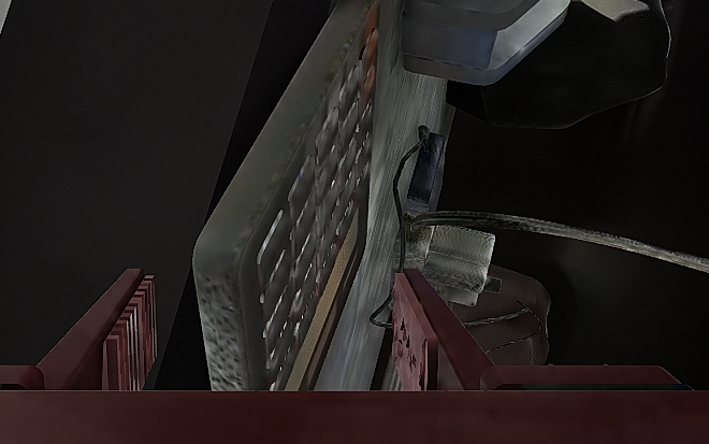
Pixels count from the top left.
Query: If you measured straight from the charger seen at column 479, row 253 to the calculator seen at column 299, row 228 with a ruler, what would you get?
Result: around 45.9 cm
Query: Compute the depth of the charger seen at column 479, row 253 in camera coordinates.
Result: around 64.7 cm
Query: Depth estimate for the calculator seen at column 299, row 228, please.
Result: around 20.4 cm
